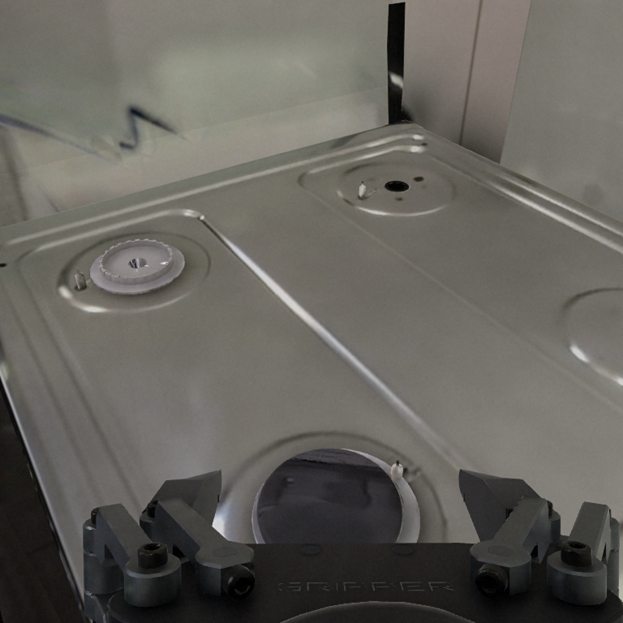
Operator: is the surface at (x=17, y=328) closer than 30 cm to the camera
Write 1 for yes and 0 for no.
Robot: 0
Operator: Is it more than 20 cm from the camera to the surface at (x=357, y=599)? Write 1 for yes and 0 for no.
Robot: 0
Operator: The surface at (x=507, y=288): how much farther than the surface at (x=96, y=367)? Round it.
Robot: Approx. 7 cm.
Operator: Please verify whether the lens is less than 23 cm from the surface at (x=336, y=397). Write 1 for yes and 0 for no.
Robot: 0
Operator: Determine the distance from the surface at (x=507, y=288) to the surface at (x=96, y=367). Round it.
Robot: Approx. 29 cm.
Operator: How far into the scene is the surface at (x=422, y=407), counting from the camera? Round it.
Robot: Approx. 36 cm.
Operator: The surface at (x=101, y=436) is how far from the camera? Round it.
Robot: Approx. 35 cm.
Operator: How distant is the surface at (x=336, y=397) from the surface at (x=357, y=599)? Round it.
Robot: Approx. 26 cm.
